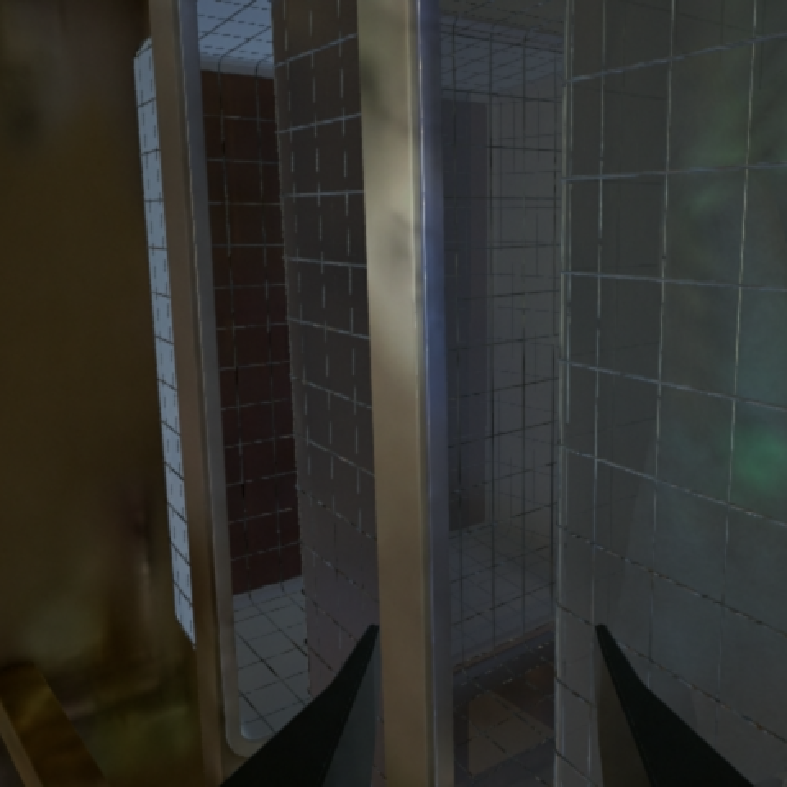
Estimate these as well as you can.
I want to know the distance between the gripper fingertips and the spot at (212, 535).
37.9cm away.
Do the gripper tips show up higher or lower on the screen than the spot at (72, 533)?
In the photo, the gripper tips appear lower than the spot at (72, 533).
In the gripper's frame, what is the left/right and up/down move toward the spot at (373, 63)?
Move the gripper 4.6cm to the left and 16.6cm up.
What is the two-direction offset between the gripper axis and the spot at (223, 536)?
The in-plane displacement from the gripper axis to the spot at (223, 536) amounts to 17.3cm to the left and 10.2cm down.
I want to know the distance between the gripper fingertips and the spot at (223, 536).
37.9cm away.
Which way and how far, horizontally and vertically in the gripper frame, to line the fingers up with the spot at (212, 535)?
Move 17.9cm to the left and 9.9cm down.
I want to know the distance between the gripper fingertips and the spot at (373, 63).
23.6cm away.
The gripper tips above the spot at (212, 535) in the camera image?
No.
